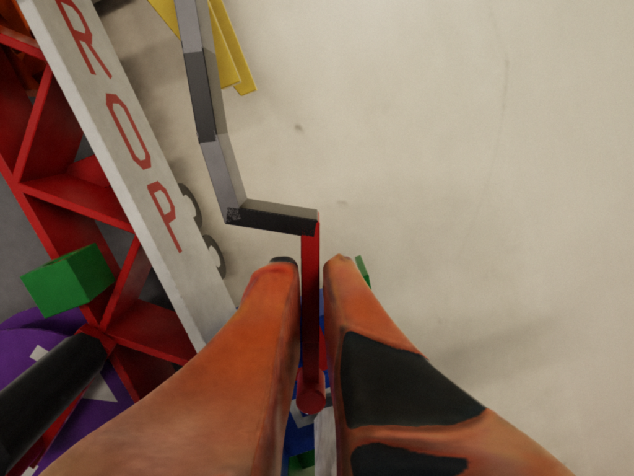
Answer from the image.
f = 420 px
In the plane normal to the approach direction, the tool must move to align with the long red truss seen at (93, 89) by six centimetres to the left and four centimetres up.
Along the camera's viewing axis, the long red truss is twelve centimetres out.
